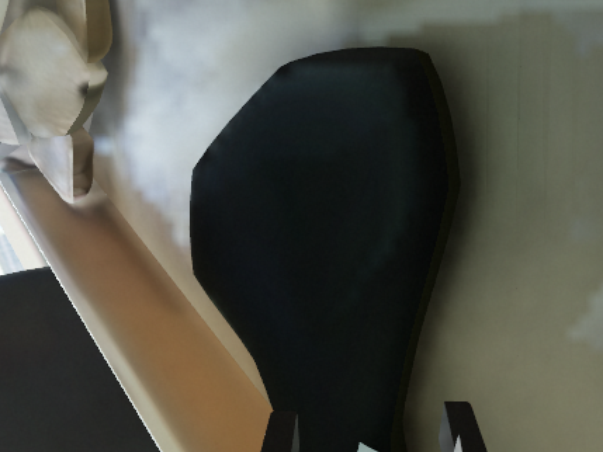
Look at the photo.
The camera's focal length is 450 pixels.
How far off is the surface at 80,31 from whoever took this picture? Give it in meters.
0.330 meters
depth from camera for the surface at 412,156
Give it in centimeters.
12.6 centimeters
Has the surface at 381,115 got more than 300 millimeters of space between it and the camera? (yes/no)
no
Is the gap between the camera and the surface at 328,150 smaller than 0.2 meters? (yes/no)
yes
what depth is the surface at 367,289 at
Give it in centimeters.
15.2 centimeters
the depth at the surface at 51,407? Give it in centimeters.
92.7 centimeters
